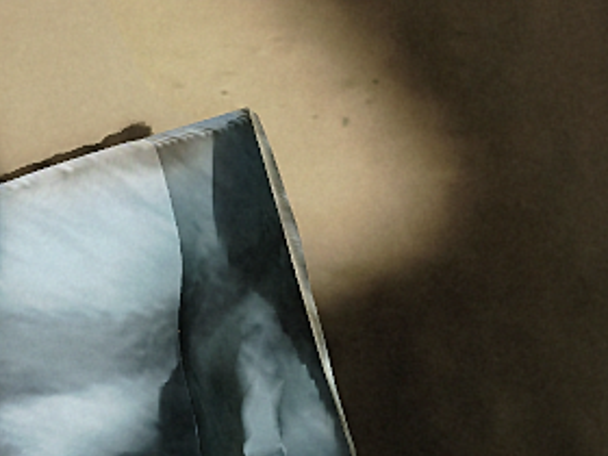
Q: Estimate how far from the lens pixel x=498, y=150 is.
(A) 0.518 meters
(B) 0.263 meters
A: (B) 0.263 meters
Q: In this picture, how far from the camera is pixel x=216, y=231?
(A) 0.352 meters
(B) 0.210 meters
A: (B) 0.210 meters
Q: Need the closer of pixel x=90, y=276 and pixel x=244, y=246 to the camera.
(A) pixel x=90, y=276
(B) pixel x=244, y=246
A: (B) pixel x=244, y=246
